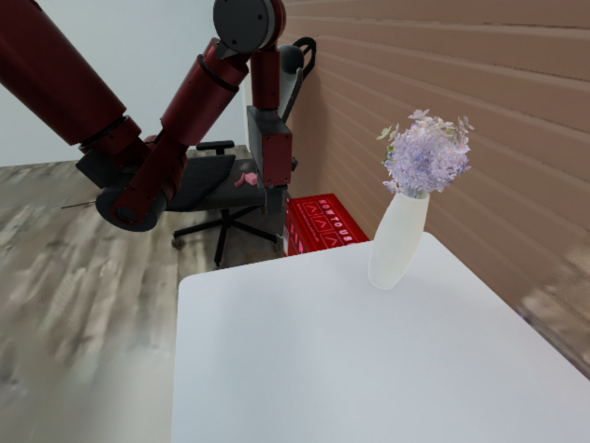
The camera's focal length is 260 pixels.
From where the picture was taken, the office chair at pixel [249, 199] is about 1.343 m away.
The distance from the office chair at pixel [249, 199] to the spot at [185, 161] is 0.904 m.
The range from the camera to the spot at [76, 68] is 0.276 m.
